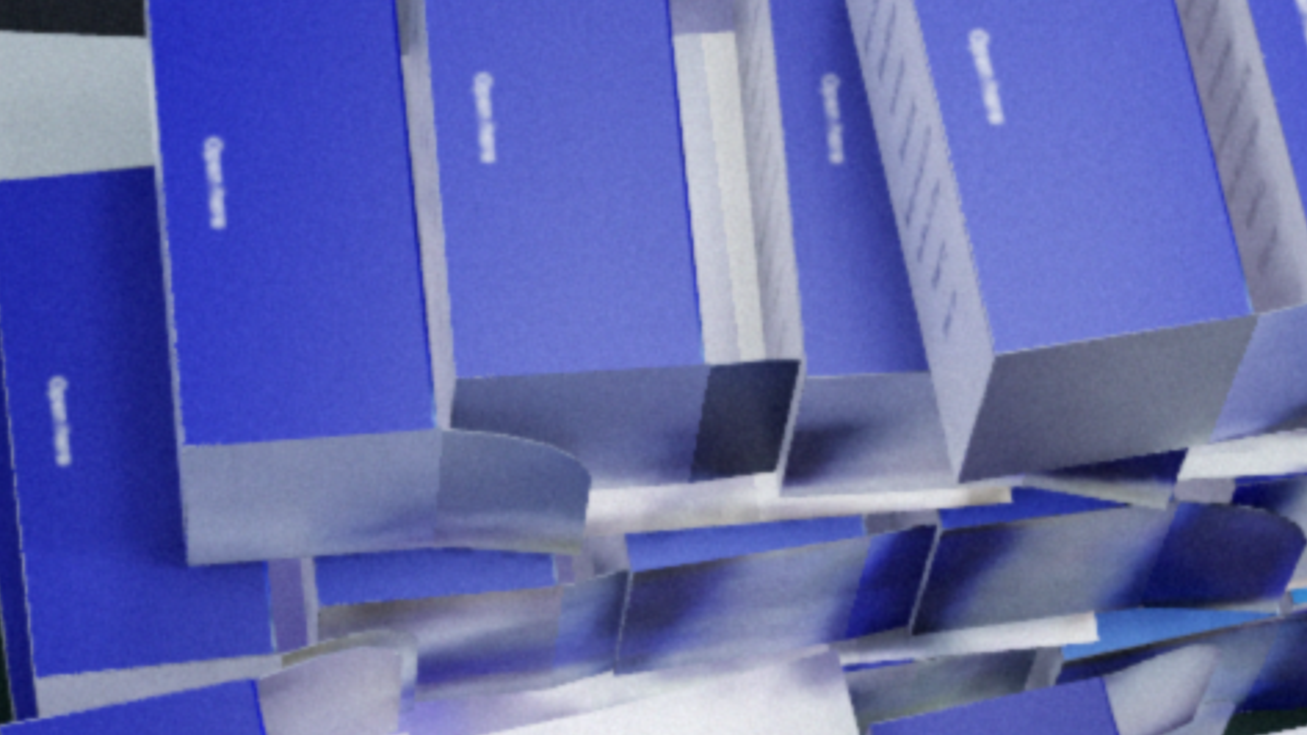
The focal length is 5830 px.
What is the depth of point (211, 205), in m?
1.27
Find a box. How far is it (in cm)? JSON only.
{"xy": [346, 291], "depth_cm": 126.6}
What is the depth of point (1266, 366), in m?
1.23
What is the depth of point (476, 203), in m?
1.28
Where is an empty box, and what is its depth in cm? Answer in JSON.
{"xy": [504, 642], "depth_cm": 135.4}
